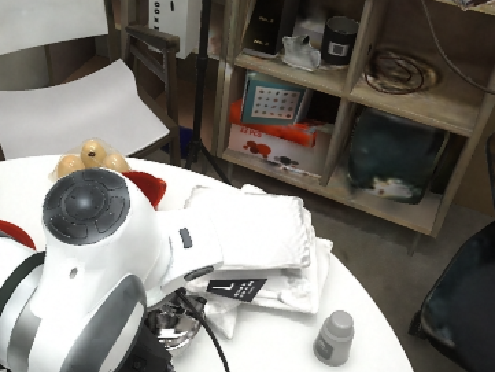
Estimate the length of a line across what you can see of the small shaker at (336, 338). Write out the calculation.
Real span ≈ 4.1 cm
Endpoints: (319, 330), (351, 345)
Span in the image = √((351 - 319)² + (345 - 330)²) = 35 px
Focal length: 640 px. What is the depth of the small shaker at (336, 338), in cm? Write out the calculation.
Distance from the camera = focal length · real span / span in the image = 640 · 4.1 / 35 = 75.0 cm
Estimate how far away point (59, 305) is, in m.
0.487
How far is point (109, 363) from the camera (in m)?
0.515
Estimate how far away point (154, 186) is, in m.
0.951
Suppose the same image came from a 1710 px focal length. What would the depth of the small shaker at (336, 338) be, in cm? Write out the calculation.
Distance from the camera = focal length · real span / span in the image = 1710 · 4.1 / 35 = 200.3 cm
